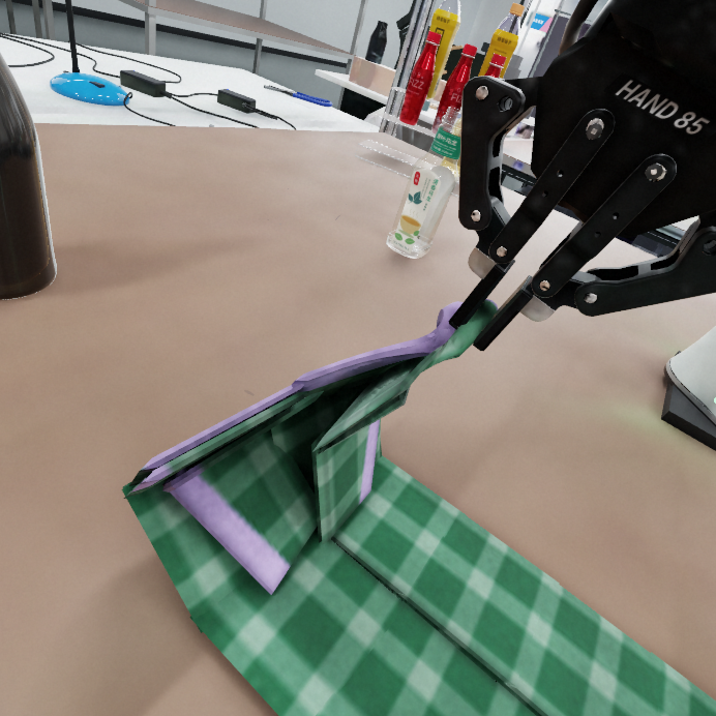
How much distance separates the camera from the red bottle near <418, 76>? 104.0 centimeters
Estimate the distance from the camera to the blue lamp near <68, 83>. 87.2 centimeters
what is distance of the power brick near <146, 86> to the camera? 103.5 centimeters
